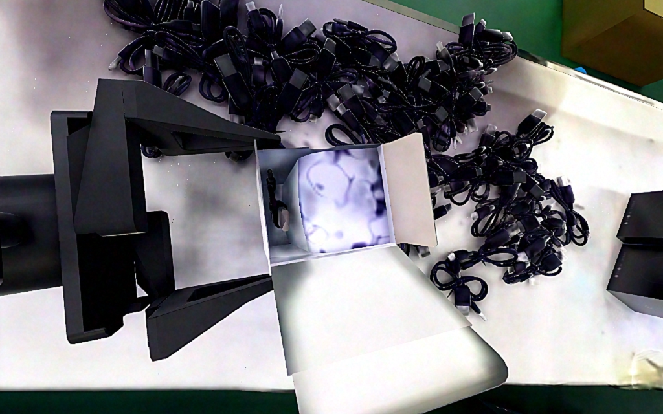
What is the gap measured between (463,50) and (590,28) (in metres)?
1.580

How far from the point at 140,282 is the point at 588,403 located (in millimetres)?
487

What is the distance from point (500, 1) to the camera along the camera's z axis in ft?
4.382

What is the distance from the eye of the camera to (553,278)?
0.324m

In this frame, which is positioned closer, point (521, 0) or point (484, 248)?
point (484, 248)

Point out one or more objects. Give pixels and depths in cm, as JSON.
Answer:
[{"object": "black cord", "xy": [493, 242], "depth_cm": 28.0}, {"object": "bagged gadget", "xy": [324, 187], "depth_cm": 14.6}]

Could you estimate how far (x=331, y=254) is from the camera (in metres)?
0.139

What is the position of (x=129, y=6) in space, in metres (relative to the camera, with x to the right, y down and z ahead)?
(-0.156, -0.156, 0.217)

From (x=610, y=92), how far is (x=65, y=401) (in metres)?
0.660

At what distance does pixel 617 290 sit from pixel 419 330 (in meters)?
0.393

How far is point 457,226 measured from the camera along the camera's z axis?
296 millimetres

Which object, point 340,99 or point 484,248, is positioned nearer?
point 340,99

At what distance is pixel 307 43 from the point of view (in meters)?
0.252

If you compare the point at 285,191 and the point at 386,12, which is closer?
the point at 285,191

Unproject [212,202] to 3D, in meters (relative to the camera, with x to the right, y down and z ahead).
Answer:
(-0.101, -0.004, 0.236)

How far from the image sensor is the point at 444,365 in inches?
3.35

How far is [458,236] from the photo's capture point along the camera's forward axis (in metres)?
0.295

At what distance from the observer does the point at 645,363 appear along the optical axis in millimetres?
347
